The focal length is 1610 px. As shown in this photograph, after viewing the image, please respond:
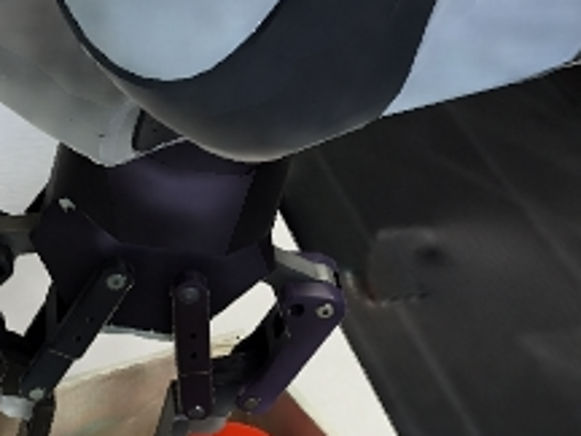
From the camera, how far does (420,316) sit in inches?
90.28

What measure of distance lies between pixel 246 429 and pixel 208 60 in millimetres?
330

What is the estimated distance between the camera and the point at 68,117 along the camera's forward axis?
418 mm

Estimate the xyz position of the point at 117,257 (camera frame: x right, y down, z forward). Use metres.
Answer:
(-0.057, 0.013, 0.525)

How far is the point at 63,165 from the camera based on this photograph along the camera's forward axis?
50.6 cm

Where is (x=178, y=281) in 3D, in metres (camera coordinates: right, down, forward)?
(-0.037, 0.021, 0.529)

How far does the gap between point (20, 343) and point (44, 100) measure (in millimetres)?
159

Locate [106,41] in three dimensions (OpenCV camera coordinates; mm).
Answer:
(-38, -36, 327)

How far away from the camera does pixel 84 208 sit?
500 millimetres

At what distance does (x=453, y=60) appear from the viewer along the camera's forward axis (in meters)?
0.336

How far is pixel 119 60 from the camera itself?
327mm

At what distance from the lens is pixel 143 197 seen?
0.486 metres

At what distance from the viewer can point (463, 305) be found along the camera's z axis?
7.636 ft

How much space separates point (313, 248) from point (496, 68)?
6.744 feet

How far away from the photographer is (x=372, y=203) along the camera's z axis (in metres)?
2.540
